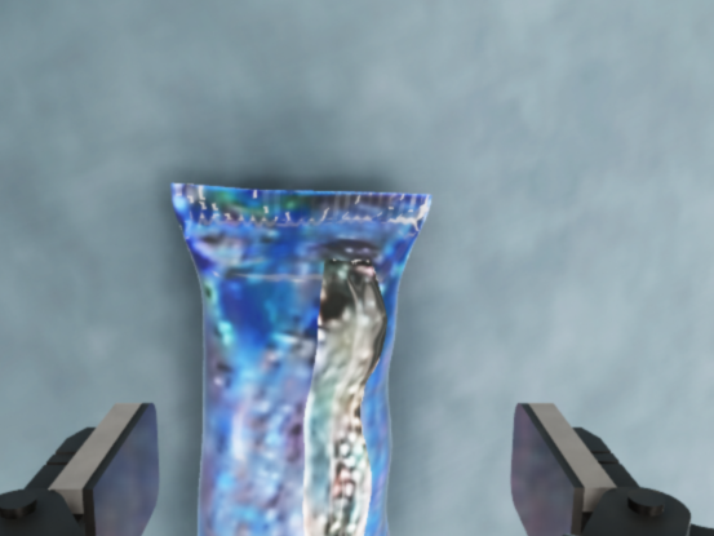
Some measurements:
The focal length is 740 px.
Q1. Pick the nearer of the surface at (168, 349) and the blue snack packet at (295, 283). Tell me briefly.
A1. It looks like the blue snack packet at (295, 283) is nearer.

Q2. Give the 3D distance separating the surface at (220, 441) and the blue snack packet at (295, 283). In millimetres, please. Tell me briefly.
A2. Roughly 45 mm.

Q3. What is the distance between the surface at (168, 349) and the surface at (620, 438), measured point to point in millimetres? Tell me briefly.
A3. Close to 135 mm.

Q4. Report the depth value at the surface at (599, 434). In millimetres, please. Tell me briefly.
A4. Its depth is about 218 mm.

